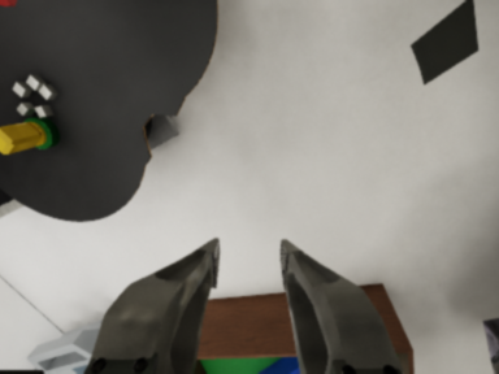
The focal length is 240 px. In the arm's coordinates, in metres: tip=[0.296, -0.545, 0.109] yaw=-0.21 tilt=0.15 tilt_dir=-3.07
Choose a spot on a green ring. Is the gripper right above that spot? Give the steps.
Green ring: pixel (50, 126)
Spot straight below the gripper: (266, 164)
Error right in the picture: about -0.160 m
Error up in the picture: about 0.061 m
Picture right, in the arm's axes = (cos(yaw), sin(yaw)) = (cos(-0.21), sin(-0.21)) = (0.978, -0.208)
Picture up, in the arm's axes = (-sin(yaw), cos(yaw)) = (0.208, 0.978)
Move = error right * picture right + error up * picture up = -0.160 * (0.978, -0.208) + 0.061 * (0.208, 0.978) = (-0.144, 0.093) m
New position = tip + move = (0.296, -0.545) + (-0.144, 0.093) = (0.152, -0.452) m
Length of the move = sqrt((-0.144)^2 + 0.093^2) = 0.171 m
Lined up (within 0.02 m)? 0.171 >= 0.02, so no
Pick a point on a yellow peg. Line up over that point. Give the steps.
Yellow peg: pixel (31, 137)
Spot straight below the gripper: (266, 164)
Error right in the picture: about -0.162 m
Error up in the picture: about 0.056 m
Picture right, in the arm's axes = (cos(yaw), sin(yaw)) = (cos(-0.21), sin(-0.21)) = (0.978, -0.208)
Picture up, in the arm's axes = (-sin(yaw), cos(yaw)) = (0.208, 0.978)
Move = error right * picture right + error up * picture up = -0.162 * (0.978, -0.208) + 0.056 * (0.208, 0.978) = (-0.147, 0.088) m
New position = tip + move = (0.296, -0.545) + (-0.147, 0.088) = (0.149, -0.457) m
Length of the move = sqrt((-0.147)^2 + 0.088^2) = 0.171 m
Already lined up (within 0.02 m)? 0.171 >= 0.02, so no
